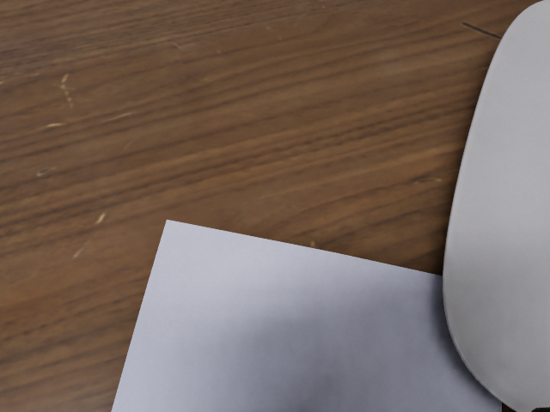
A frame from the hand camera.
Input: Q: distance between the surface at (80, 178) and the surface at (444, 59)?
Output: 192 mm.
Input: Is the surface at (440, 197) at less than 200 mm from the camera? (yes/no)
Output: No.
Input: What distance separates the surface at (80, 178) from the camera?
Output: 249 mm.
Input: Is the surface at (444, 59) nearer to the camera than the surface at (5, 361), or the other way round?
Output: The surface at (5, 361).
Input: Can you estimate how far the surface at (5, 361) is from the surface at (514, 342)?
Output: 203 mm.
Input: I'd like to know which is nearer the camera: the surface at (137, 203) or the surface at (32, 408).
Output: The surface at (32, 408).
